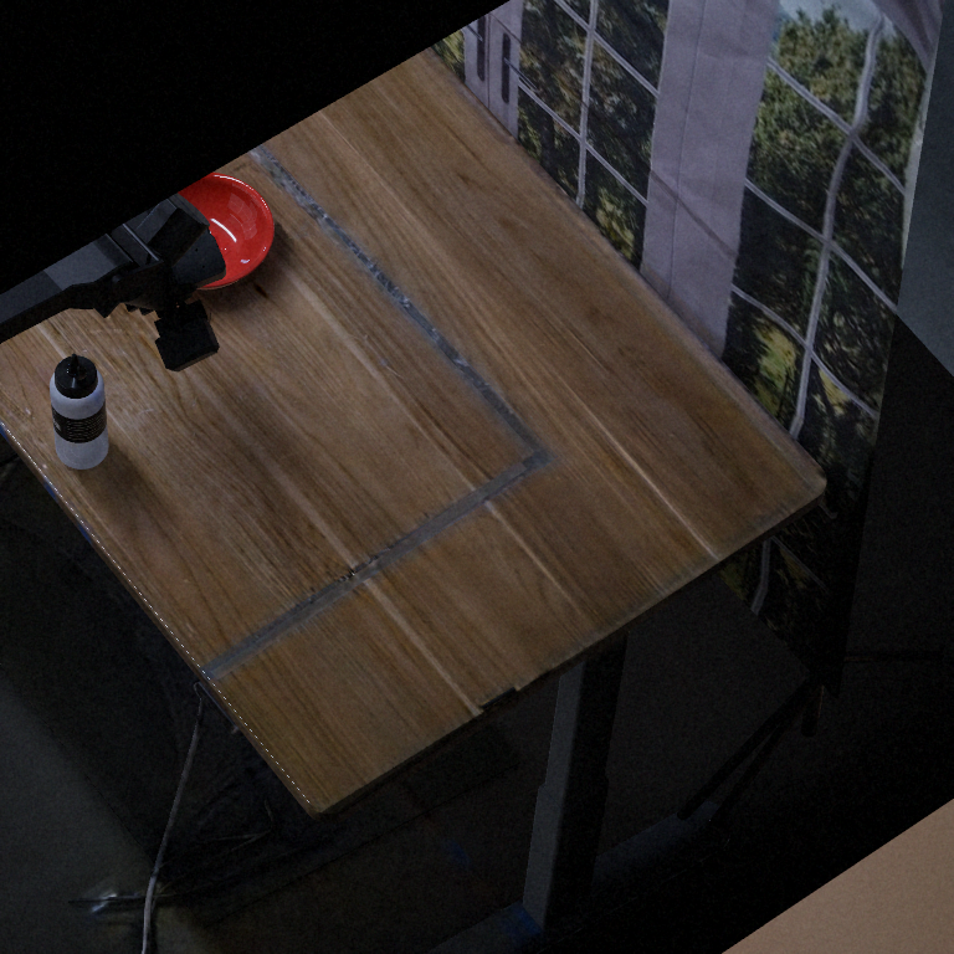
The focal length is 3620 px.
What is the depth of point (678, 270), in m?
4.285
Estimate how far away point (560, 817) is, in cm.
450.5
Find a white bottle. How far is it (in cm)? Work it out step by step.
Location: (90, 440)
Edge pixels: (53, 422), (106, 418)
Apparent span = sqrt((106 - 53)**2 + (422 - 418)**2) = 53 px
Actual span ~ 6.0 cm
Distance from the camera = focal length * actual span / apparent span = 3620 * 6.0 / 53 = 409.8 cm
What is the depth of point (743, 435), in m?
4.226
